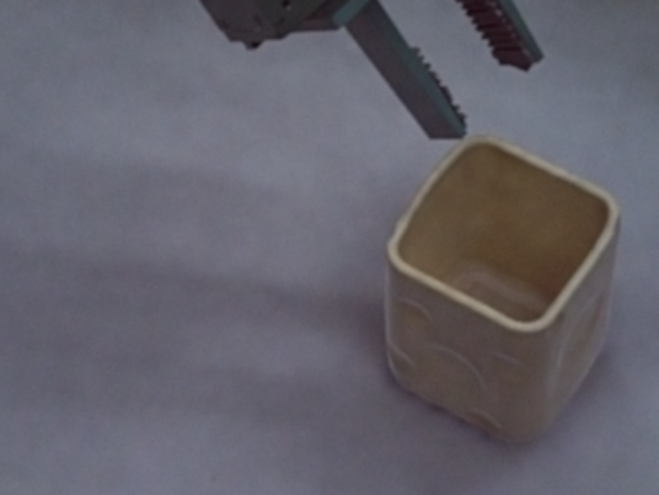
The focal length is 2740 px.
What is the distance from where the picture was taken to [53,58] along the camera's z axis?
1.353 metres

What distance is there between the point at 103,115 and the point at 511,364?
27.4 centimetres

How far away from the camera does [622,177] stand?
131.1cm

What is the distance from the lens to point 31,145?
132.7 cm

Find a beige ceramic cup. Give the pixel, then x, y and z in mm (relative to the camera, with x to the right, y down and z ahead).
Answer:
(509, 329), at (75, 34, 1143)

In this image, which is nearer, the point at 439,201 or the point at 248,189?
the point at 439,201

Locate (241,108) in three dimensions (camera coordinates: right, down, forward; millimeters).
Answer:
(-43, -68, 1336)

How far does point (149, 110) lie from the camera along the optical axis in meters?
1.336

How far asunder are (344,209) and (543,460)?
16.1cm

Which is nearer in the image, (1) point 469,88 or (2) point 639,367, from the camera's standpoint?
(2) point 639,367

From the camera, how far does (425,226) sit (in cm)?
120.4

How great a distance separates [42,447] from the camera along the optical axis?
1241 millimetres

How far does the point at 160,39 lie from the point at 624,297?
26.7cm

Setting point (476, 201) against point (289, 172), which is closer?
point (476, 201)

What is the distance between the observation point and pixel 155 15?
136.5cm

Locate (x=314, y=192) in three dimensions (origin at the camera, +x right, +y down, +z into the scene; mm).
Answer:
(-7, -26, 1310)

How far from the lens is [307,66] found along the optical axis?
53.06 inches

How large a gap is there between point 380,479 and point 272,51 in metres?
0.241
